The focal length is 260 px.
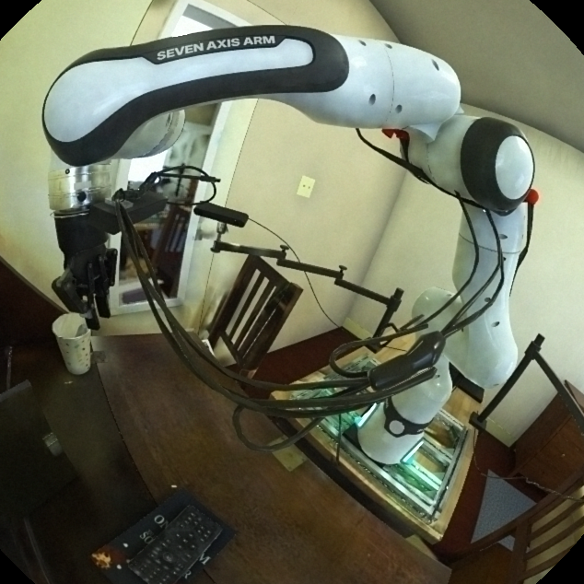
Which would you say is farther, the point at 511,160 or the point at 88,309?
the point at 88,309

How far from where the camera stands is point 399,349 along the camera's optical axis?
1.116 m

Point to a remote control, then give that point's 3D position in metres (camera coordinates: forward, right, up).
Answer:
[167,547], at (0.189, -0.153, -0.318)

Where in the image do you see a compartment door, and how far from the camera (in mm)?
(19, 422), 145 mm

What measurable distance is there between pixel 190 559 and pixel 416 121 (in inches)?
22.70

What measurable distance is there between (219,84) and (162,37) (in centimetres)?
89.8

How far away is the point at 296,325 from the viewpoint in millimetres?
2154

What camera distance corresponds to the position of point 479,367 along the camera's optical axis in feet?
1.126

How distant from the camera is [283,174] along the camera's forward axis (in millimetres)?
1275

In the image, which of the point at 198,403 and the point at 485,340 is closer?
the point at 485,340

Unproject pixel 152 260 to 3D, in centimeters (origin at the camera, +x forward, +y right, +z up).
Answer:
(99.3, -58.4, 13.5)

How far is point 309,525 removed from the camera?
338mm

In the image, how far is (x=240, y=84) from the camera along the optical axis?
0.463 ft

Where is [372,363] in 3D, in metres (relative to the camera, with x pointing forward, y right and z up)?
(0.896, 0.291, -0.256)

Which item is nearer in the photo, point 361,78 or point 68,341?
point 361,78

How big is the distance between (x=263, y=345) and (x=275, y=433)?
390 millimetres

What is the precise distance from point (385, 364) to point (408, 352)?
0.71 inches

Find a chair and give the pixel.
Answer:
(286,299)

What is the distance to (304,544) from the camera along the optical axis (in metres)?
0.297

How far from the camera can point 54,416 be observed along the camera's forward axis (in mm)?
305
